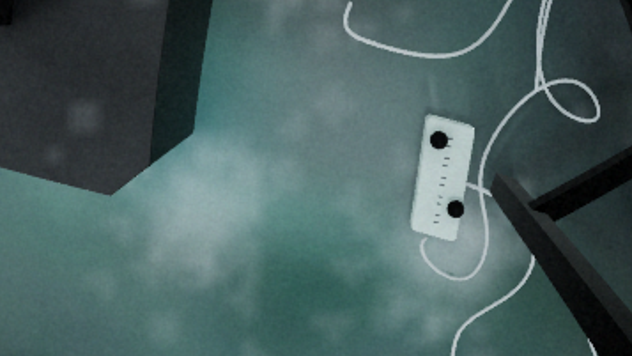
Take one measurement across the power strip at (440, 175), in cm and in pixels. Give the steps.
Real size: about 22.0 cm
Endpoints: (431, 235), (450, 120)
Apparent size = sqrt((450 - 431)^2 + (235 - 120)^2) = 117 px
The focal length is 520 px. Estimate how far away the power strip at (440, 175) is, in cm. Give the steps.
Depth = focal length * real size / apparent size = 520 * 22.0 / 117 = 97.8 cm
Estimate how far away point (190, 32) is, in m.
0.764
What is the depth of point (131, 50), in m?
0.659
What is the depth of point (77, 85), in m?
0.671
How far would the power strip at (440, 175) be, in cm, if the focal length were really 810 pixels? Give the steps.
Depth = focal length * real size / apparent size = 810 * 22.0 / 117 = 152.3 cm
